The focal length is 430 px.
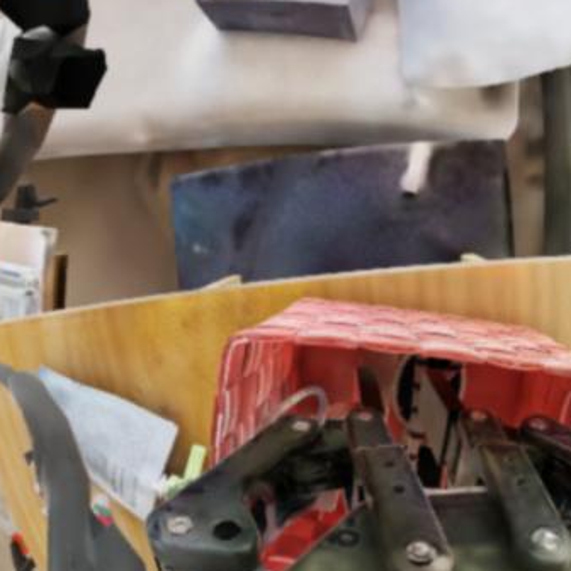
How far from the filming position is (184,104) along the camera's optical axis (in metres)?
0.85

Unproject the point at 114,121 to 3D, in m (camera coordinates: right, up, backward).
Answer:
(-0.398, 0.382, -0.897)

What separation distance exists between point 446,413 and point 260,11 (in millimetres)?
798

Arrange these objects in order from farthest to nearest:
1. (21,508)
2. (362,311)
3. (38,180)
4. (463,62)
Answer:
1. (38,180)
2. (463,62)
3. (21,508)
4. (362,311)

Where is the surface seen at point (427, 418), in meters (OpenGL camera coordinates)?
(0.052, -0.049, -0.146)

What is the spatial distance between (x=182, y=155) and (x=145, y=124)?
0.32 m

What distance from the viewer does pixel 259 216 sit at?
76.1 cm

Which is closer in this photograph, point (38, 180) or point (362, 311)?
point (362, 311)

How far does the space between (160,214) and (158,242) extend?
0.08 meters

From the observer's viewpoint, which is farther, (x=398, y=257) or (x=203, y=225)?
(x=203, y=225)

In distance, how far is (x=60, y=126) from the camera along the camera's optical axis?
0.93m

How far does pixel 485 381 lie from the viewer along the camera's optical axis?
182 millimetres

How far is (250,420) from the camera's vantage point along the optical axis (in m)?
0.15

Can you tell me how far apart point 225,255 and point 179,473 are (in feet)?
1.89

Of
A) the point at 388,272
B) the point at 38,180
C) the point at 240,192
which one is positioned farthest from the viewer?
the point at 38,180

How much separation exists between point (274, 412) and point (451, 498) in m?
0.09

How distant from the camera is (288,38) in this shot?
0.76 meters

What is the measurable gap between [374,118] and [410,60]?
134 mm

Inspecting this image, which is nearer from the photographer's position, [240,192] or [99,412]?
[99,412]

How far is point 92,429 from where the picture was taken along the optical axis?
0.756ft

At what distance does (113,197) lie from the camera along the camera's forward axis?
4.231 ft

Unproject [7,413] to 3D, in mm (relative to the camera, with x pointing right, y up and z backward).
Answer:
(-216, -89, -273)

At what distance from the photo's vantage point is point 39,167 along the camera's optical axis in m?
1.36
